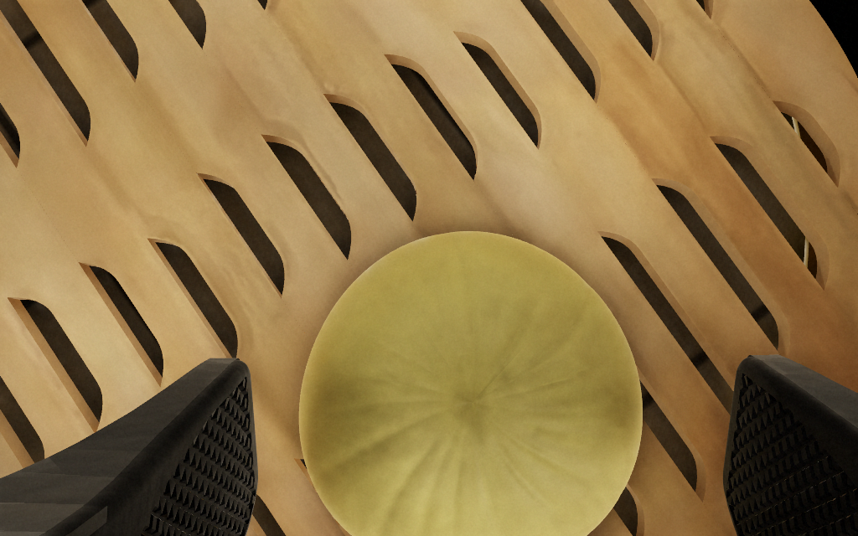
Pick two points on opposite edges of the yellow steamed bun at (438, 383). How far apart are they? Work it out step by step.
Actual size: about 5.2 cm
Opposite edges: (302, 383), (639, 383)
Apparent size = 639 - 302 = 337 px
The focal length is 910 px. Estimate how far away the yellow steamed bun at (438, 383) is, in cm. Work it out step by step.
Depth = focal length * actual size / apparent size = 910 * 5.2 / 337 = 14.0 cm
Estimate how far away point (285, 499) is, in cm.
16.4
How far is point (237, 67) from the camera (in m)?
0.173
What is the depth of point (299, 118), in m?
0.172
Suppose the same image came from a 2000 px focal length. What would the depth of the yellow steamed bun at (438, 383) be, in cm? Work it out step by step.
Depth = focal length * actual size / apparent size = 2000 * 5.2 / 337 = 30.9 cm
